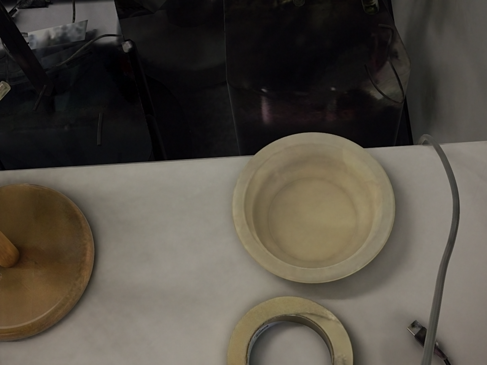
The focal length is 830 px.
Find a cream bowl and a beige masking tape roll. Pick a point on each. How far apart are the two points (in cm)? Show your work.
Cream bowl: pixel (300, 223), depth ≈ 83.8 cm
Beige masking tape roll: pixel (239, 350), depth ≈ 76.5 cm
Gap in the image plane ≈ 13.0 cm
Depth gap = 83.8 - 76.5 = 7.3 cm
Distance = sqrt(gap in the image plane^2 + depth gap^2) = sqrt(13.0^2 + 7.3^2) = 14.9 cm
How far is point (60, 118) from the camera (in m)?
1.303
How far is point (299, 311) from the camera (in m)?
0.777
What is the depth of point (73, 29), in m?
1.338
